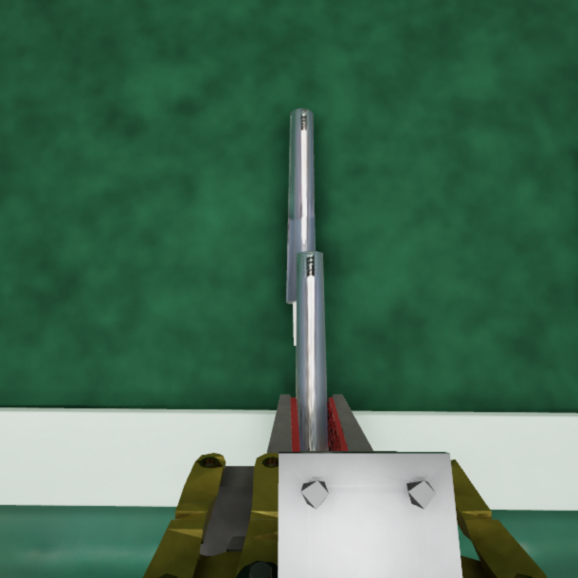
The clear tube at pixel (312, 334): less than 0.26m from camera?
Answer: Yes
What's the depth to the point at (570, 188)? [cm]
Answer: 23.6cm
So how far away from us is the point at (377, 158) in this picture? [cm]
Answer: 23.7cm
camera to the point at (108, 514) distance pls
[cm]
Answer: 20.1cm
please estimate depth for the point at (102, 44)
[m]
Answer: 0.248m
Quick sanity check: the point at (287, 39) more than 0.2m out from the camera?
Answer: Yes
